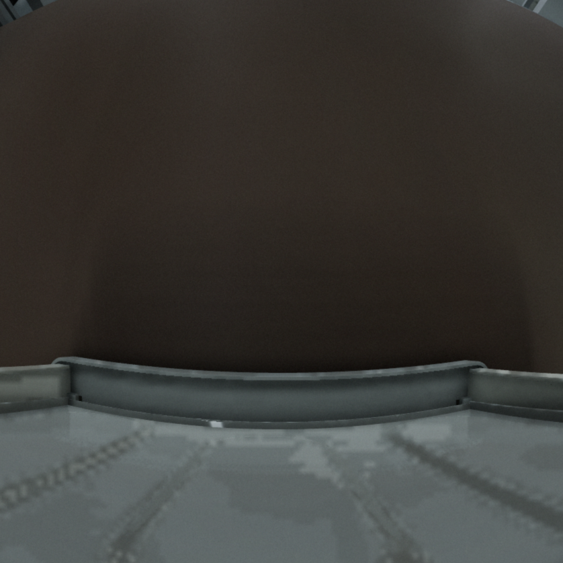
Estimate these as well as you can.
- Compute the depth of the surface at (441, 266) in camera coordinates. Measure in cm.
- The camera is 20 centimeters from the surface at (441, 266).
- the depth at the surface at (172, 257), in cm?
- The camera is 20 centimeters from the surface at (172, 257).
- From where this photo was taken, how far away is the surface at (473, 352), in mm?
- I'd say 191 millimeters.
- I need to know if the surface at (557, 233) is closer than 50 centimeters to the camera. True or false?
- True.
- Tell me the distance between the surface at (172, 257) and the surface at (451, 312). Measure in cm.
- Approximately 19 centimeters.
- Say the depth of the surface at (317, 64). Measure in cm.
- Close to 23 centimeters.
